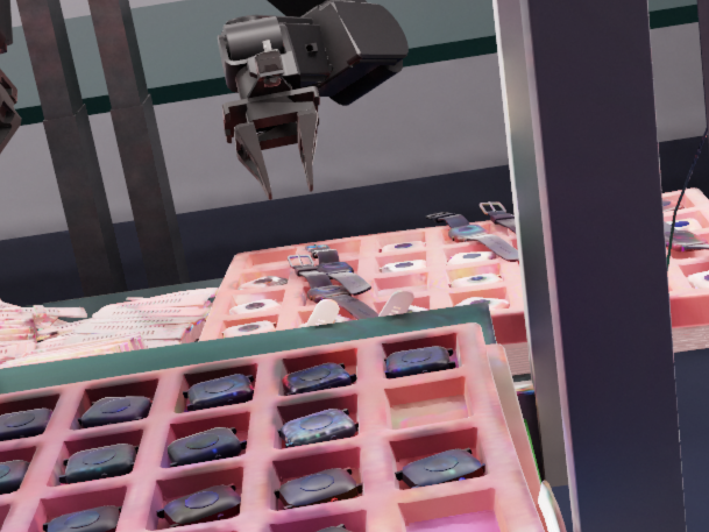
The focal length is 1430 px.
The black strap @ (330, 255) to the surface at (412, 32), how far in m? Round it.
1.6 m

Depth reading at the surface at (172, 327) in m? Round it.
1.4 m

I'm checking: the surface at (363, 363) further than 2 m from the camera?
no

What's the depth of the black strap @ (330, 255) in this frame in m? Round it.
1.5 m

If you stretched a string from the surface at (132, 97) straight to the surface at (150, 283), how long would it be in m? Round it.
0.3 m

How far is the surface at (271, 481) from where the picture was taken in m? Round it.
0.8 m

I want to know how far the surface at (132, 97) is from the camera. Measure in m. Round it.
1.9 m

